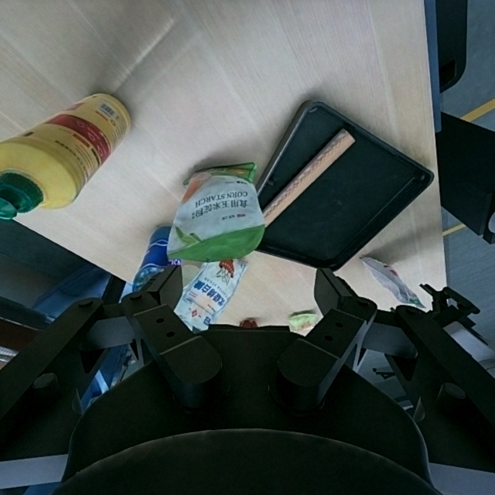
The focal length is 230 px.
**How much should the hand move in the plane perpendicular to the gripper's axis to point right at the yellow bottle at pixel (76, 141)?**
left 16.0 cm, up 9.3 cm

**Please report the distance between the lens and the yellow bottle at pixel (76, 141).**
21.5 cm

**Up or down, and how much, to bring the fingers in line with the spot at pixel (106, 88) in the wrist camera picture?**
up 17.0 cm

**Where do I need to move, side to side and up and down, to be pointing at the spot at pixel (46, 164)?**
left 16.0 cm, up 7.1 cm

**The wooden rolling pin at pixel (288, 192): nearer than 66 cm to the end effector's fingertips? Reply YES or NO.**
YES

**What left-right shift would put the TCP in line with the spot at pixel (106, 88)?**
left 19.0 cm

